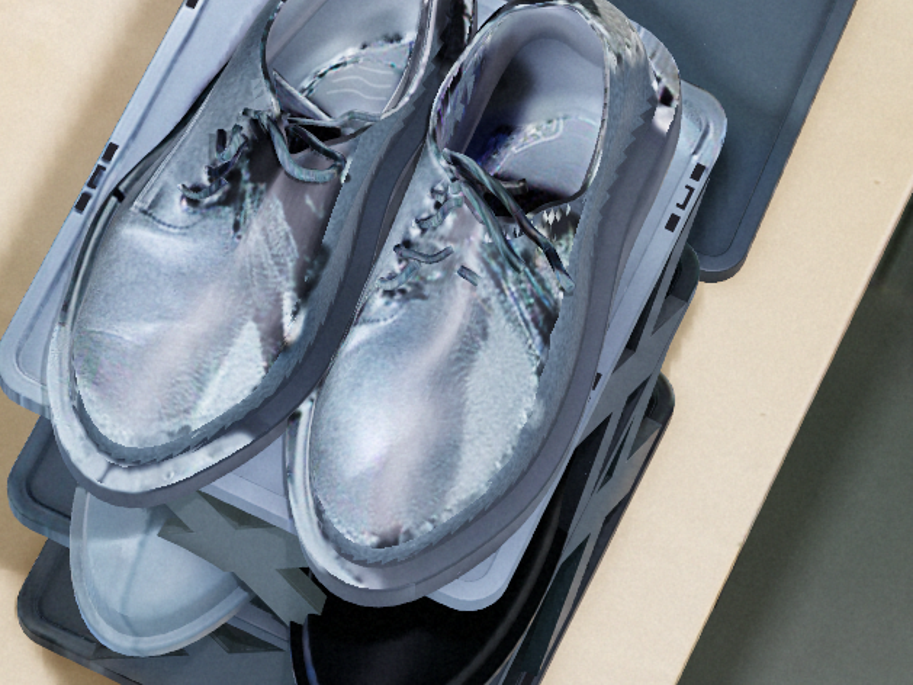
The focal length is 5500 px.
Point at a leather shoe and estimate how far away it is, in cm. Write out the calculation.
Position in the image: (230, 216)
Edges: (145, 156), (374, 259)
Apparent span = √((374 - 145)² + (259 - 156)²) = 251 px
True span ≈ 11.2 cm
Depth = focal length × true span / apparent span = 5500 × 11.2 / 251 = 245.4 cm
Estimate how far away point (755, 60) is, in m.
2.841
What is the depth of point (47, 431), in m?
2.569
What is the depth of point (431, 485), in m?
2.335
